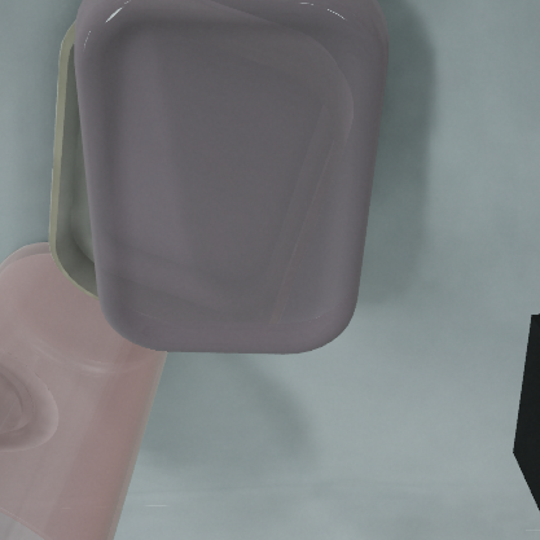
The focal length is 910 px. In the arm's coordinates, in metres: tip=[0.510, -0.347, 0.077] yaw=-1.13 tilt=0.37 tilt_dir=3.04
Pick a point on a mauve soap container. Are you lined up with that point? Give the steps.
Mauve soap container: at (259, 240)
Going straight down, the gripper lands at: (293, 172)
Gap right in the picture: about -0.008 m
Gap up in the picture: about -0.019 m
Picture right, in the arm's axes = (cos(yaw), sin(yaw)) = (cos(-1.13), sin(-1.13)) = (0.427, -0.904)
Picture up, in the arm's axes = (-sin(yaw), cos(yaw)) = (0.904, 0.427)
Move = gap right * picture right + gap up * picture up = -0.008 * (0.427, -0.904) + (-0.019) * (0.904, 0.427) = (-0.021, -0.001) m
Target = tip + move = (0.510, -0.347) + (-0.021, -0.001) = (0.489, -0.348) m
Distance to move = sqrt((-0.021)^2 + (-0.001)^2) = 0.021 m
Lined up (within 0.02 m)? 0.021 >= 0.02, so no
